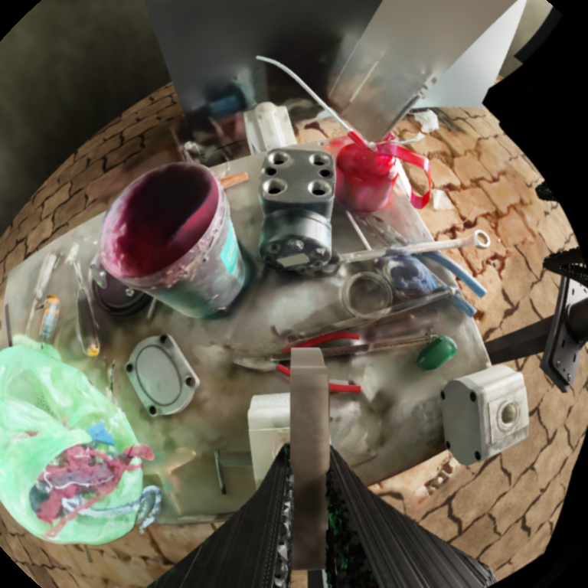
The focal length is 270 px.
Tell me the sideways distance I'd have to cover to line up with the large open bucket near (140, 242).
A: left by 18.1 cm
B: right by 18.1 cm

A: left by 18.1 cm

teleop check: sideways distance from claw to the grey metal cover near (168, 387)?
A: left by 15.3 cm
B: right by 15.3 cm

A: left by 15.3 cm

How far ahead of the fingertips is the large open bucket near (140, 242), measured along the gripper's pointing direction?
A: 155.2 cm
B: 78.6 cm
C: 39.8 cm
D: 20.2 cm

D: 20.2 cm

how far forward must the claw go to be level with the grey metal cover near (168, 387)
A: 8.5 cm
B: 17.1 cm
C: 34.5 cm

B: 17.1 cm

